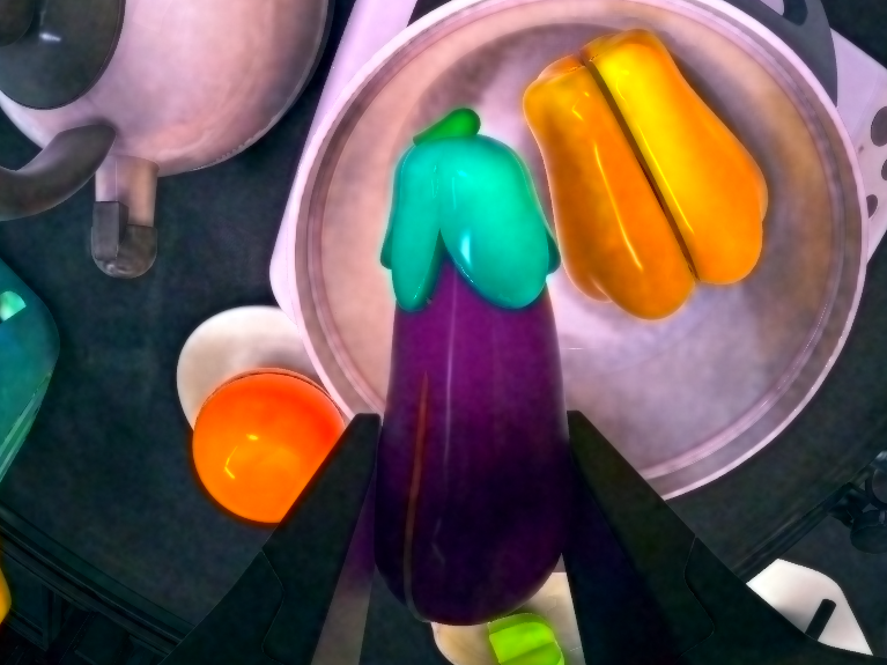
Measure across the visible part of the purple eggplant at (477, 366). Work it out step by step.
True size ≈ 2.4 cm
Edge pixels: (389, 364), (562, 369)
Apparent size = √((562 - 389)² + (369 - 364)²) = 173 px
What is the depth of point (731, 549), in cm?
25.2
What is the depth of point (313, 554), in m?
0.067
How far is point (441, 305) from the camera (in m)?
0.077
